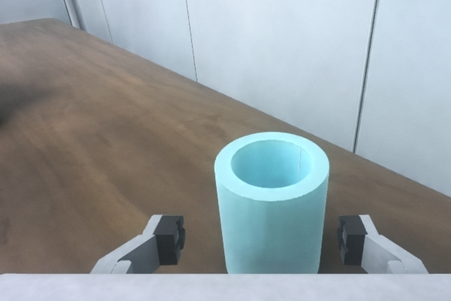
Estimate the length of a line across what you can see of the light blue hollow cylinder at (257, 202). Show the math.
Real size ≈ 5.8 cm
Opposite edges: (218, 202), (325, 202)
Size in pixels = 325 − 218 = 107 px
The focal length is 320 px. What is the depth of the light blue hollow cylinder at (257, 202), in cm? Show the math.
Depth = focal length × real size / size in pixels = 320 × 5.8 / 107 = 17.3 cm
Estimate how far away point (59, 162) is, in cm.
31.8
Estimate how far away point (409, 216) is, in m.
0.25
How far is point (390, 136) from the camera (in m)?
0.36
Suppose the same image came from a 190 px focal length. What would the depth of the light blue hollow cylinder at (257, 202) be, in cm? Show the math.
Depth = focal length × real size / size in pixels = 190 × 5.8 / 107 = 10.3 cm
